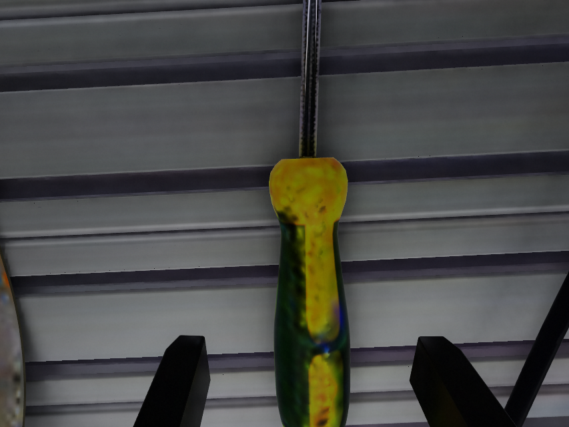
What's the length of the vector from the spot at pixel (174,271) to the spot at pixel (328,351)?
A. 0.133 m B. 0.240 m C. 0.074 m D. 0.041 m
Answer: C
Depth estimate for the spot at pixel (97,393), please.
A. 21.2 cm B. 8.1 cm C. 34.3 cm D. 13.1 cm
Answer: D
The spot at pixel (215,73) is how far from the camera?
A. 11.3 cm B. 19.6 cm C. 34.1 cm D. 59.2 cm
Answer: A
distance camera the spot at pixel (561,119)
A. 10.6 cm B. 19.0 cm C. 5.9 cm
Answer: A
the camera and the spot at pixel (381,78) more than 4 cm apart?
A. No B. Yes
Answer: B
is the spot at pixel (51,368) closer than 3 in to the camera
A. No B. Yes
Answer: A
